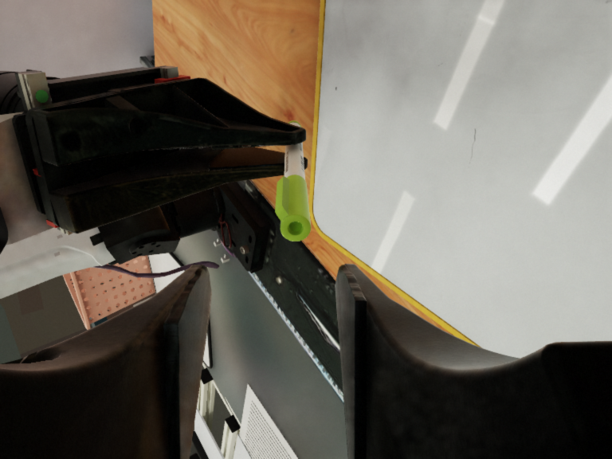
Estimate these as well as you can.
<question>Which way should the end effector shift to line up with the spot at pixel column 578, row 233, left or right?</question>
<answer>Right.</answer>
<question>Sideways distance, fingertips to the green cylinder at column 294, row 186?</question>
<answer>Right by 0.007 m.</answer>
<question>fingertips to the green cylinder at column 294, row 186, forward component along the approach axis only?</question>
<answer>0.052 m.</answer>
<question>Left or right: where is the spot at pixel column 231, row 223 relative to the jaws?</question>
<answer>Left.</answer>
